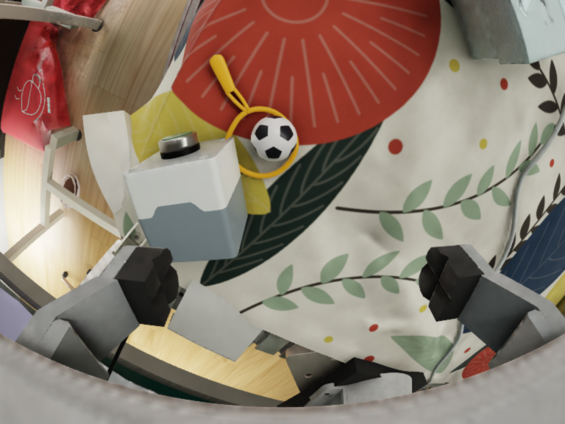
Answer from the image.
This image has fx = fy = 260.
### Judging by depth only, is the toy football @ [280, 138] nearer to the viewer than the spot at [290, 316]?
Yes.

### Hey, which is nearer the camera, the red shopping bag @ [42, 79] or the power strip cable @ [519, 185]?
The power strip cable.

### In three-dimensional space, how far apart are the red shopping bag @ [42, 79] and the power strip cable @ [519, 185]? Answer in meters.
1.49 m.

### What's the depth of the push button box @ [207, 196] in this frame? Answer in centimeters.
16 cm.

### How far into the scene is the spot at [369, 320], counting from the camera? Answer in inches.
12 in.

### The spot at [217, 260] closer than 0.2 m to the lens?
No.

